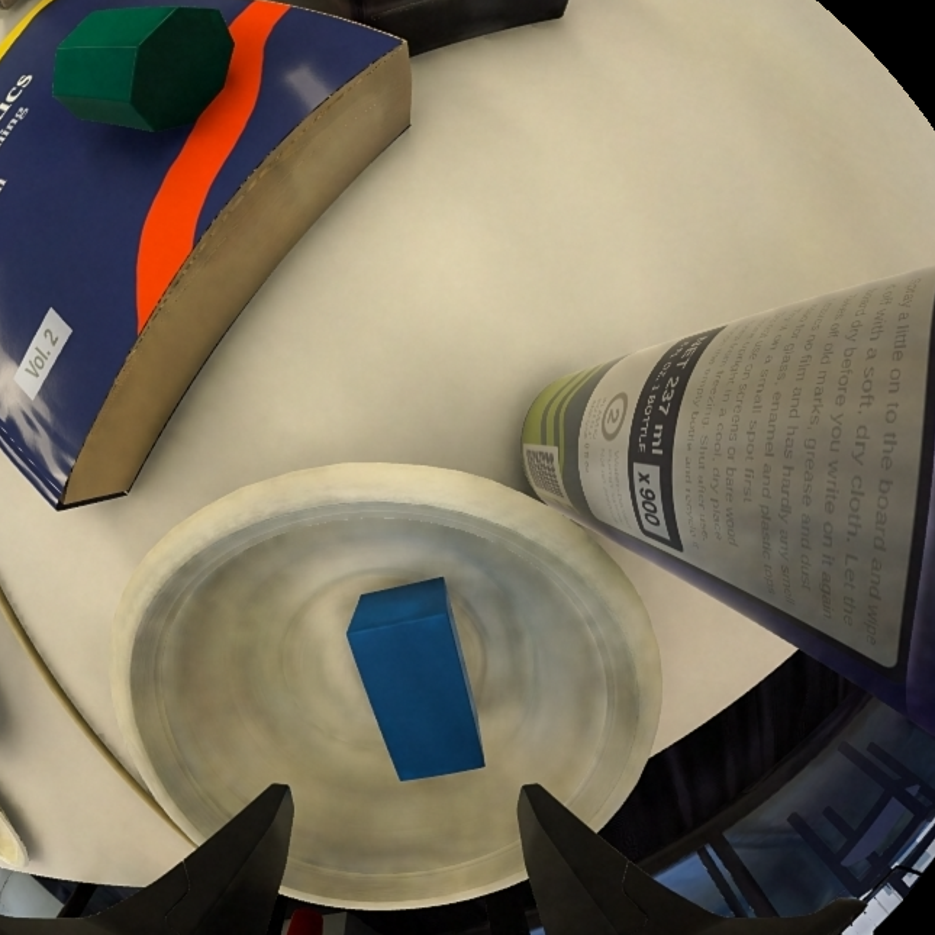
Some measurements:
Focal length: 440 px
Question: need to line the fingers up with the wooden stick @ 7,615, which way, left or right?
Answer: Left

Question: I need the approach-axis distance from the fingertips to the blue block @ 426,666.
Answer: 3.4 cm

Question: How much left-right adjustment before the fingers are lined up with the blue block @ 426,666?
Answer: Right 0.6 cm

Question: Distance between end-effector fingertips and the blue textbook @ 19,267?
Answer: 19.7 cm

Question: Aligning with pixel 218,65. Lateral correction? Vertical correction?
Answer: Left 5.4 cm, up 19.6 cm

Question: Figure out whether pixel 139,744 lies left or right of the hand.
Answer: Left

